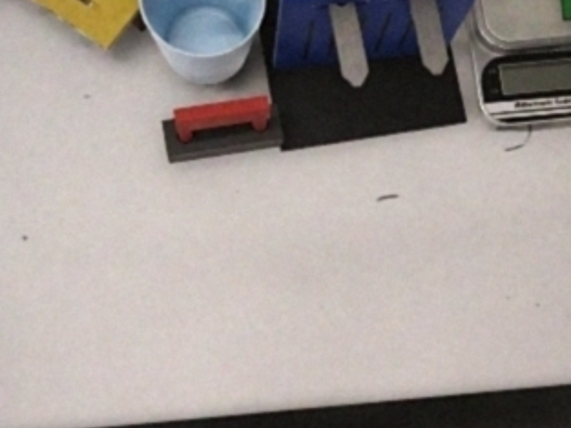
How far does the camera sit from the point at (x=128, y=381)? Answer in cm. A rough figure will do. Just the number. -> 65
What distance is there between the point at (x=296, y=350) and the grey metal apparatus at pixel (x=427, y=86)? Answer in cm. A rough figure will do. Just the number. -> 20
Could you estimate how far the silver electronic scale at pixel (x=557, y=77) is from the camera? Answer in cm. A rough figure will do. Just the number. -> 68
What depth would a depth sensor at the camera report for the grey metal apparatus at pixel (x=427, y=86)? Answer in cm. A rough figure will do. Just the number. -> 70
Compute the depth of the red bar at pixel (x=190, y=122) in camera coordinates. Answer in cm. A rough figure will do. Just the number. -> 63
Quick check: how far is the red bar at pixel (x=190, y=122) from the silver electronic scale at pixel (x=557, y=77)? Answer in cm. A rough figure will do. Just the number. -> 25
